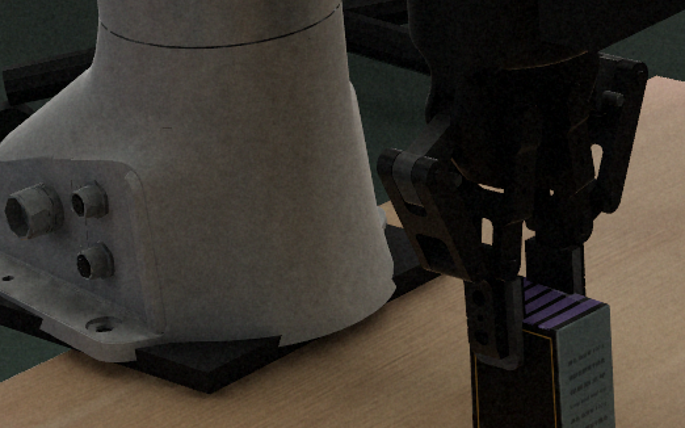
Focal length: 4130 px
Input: So how far away from us is the spot at pixel 616,168 in this picture?
A: 4.3 metres
B: 2.6 metres
C: 1.0 metres
D: 1.6 metres
Output: D
Input: what is distance of the spot at pixel 130,306 to the camera
A: 1.3 metres
B: 2.8 metres
C: 1.9 metres
D: 0.9 metres
Output: C
Input: What's the range from the camera to the spot at pixel 370,273?
A: 1.9 metres
B: 3.5 metres
Output: A
Input: depth from camera for the spot at pixel 276,184
A: 1.8 metres
B: 3.7 metres
Output: A
